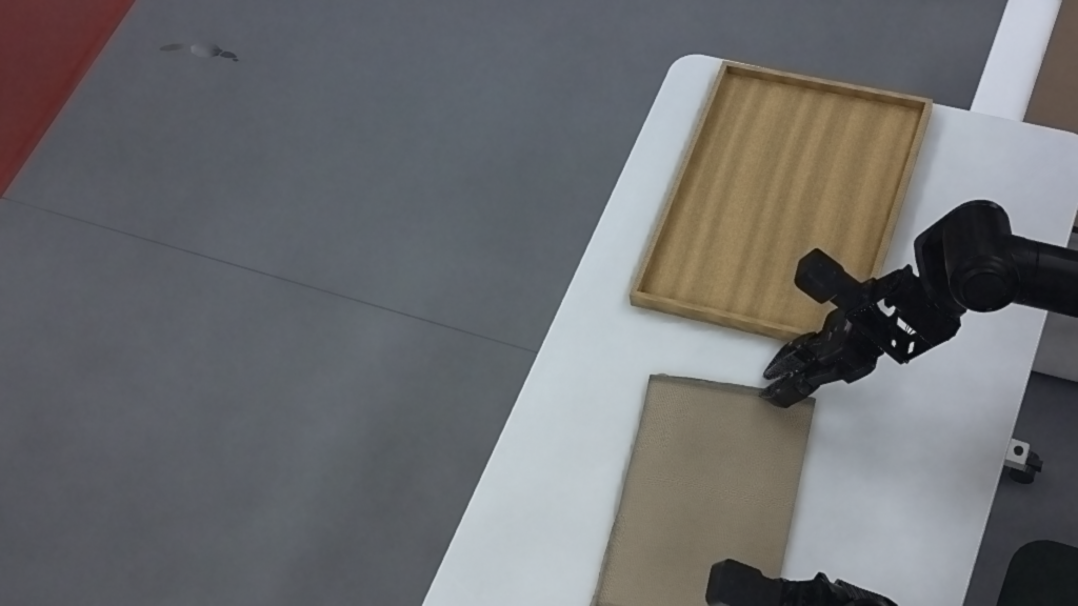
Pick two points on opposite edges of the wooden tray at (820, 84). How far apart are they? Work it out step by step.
Physical size ≈ 28.2 cm
Endpoints: (727, 67), (925, 104)
Size in the image = sqrt((925 - 727)^2 + (104 - 67)^2) = 201 px
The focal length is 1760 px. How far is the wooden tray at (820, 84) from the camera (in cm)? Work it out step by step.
Depth = focal length * physical size / size in the image = 1760 * 28.2 / 201 = 246.9 cm
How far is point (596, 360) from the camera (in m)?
2.28
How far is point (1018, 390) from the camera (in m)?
2.18
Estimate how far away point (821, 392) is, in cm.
221.0
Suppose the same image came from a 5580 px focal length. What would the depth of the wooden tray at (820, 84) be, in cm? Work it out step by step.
Depth = focal length * physical size / size in the image = 5580 * 28.2 / 201 = 782.9 cm
